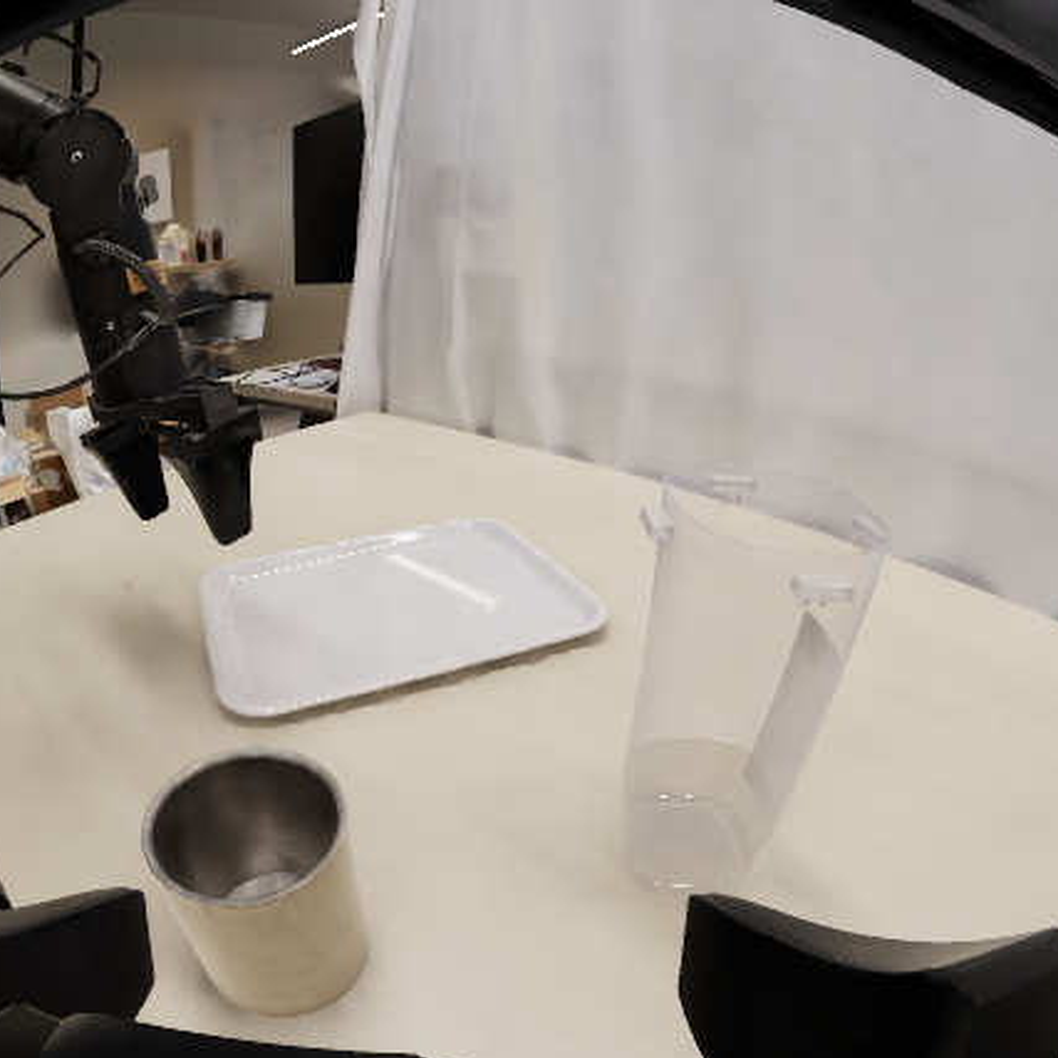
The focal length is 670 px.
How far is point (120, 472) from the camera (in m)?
0.398
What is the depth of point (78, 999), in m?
0.078
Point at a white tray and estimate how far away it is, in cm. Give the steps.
Location: (372, 625)
Opposite edges: (208, 648), (571, 575)
Size in pixels = sqrt((571 - 208)^2 + (648 - 575)^2) = 370 px
Physical size: about 26.2 cm
Distance from the camera = focal length * physical size / size in pixels = 670 * 26.2 / 370 = 47.4 cm
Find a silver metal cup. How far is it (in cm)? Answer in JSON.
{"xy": [271, 945], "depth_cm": 18.3}
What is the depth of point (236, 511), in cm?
35.9
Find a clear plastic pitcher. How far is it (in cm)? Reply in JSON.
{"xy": [742, 581], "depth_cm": 17.6}
